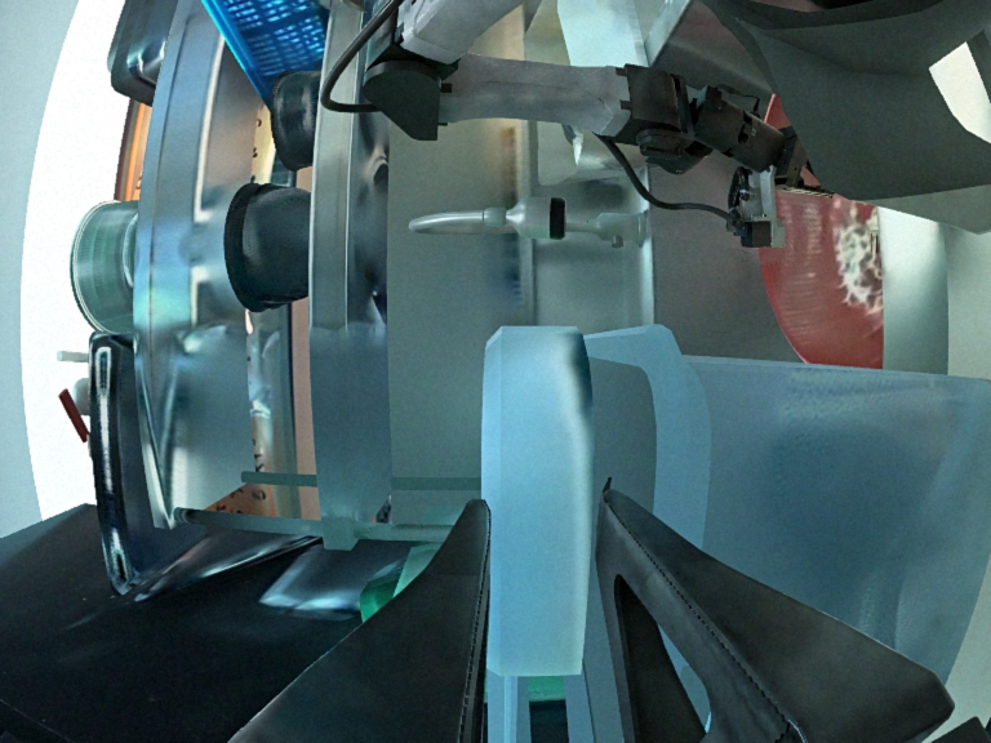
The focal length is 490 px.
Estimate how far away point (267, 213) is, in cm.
56.6
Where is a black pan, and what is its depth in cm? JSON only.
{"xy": [236, 214], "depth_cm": 55.9}
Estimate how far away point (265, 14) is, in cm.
51.1
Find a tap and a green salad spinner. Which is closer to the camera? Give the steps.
Tap: pixel (529, 213), depth ≈ 44.8 cm
Green salad spinner: pixel (102, 272), depth ≈ 54.8 cm
Depths: 44.8 < 54.8
Answer: tap
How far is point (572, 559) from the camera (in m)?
0.098
